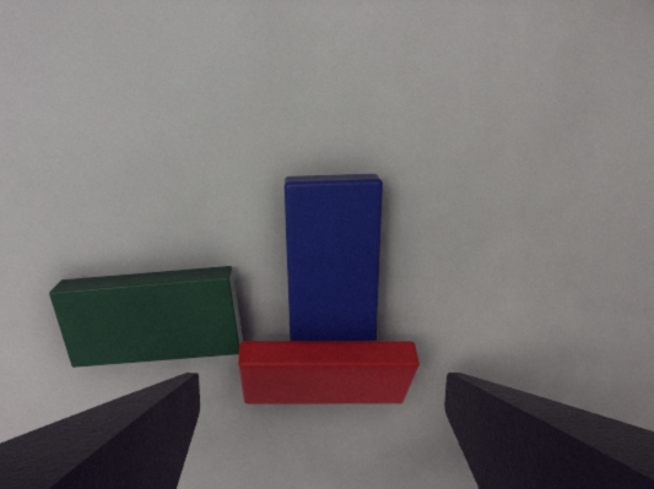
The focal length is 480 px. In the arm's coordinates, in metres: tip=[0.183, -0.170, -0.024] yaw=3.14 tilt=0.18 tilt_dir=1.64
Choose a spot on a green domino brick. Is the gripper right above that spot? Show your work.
Green domino brick: at (141, 331)
Spot straight below the gripper: (321, 380)
Gap right in the image ≈ -0.043 m
Gap up in the image ≈ 0.011 m
Image right, in the arm's axes = (cos(yaw), sin(yaw)) = (cos(3.14), sin(3.14)) = (-1.000, 0.002)
Image up, in the arm's axes = (-sin(yaw), cos(yaw)) = (-0.002, -1.000)
Move = gap right · image right + gap up · image up = -0.043 · (-1.000, 0.002) + 0.011 · (-0.002, -1.000) = (0.043, -0.011) m
Goal = tip + move = (0.183, -0.170) + (0.043, -0.011) = (0.226, -0.181) m
Distance to move = √(0.043² + (-0.011)²) = 0.044 m
Lined up (within 0.02 m)? 0.044 ≥ 0.02, so no
